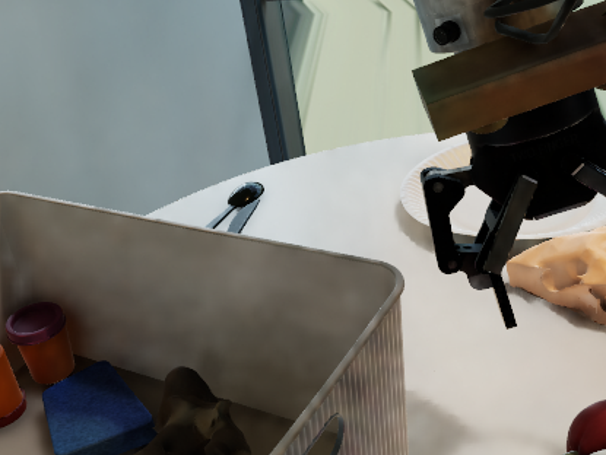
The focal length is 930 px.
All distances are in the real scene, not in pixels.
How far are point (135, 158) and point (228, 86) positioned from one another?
0.46 meters

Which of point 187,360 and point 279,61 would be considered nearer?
point 187,360

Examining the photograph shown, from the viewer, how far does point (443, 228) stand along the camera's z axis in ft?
1.77

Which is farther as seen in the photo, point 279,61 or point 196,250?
point 279,61

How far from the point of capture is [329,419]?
510 mm

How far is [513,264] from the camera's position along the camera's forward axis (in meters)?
0.80

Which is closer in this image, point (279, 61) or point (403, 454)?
point (403, 454)

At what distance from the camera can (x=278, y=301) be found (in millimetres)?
650

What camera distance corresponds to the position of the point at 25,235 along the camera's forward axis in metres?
0.77

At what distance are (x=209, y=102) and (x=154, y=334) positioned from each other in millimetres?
1243

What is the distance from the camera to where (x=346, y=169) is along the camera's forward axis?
104.9 centimetres

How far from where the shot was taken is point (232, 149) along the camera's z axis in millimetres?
2064

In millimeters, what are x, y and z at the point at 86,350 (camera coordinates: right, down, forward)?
(-184, 105, 802)

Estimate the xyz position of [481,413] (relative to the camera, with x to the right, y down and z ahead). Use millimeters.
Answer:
(130, 135, 691)

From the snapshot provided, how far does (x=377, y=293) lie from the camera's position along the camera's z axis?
1.965ft

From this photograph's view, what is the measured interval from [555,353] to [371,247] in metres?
0.23

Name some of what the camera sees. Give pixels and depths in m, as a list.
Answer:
- blue sponge (76, 406): 0.729 m

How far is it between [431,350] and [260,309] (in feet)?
0.56
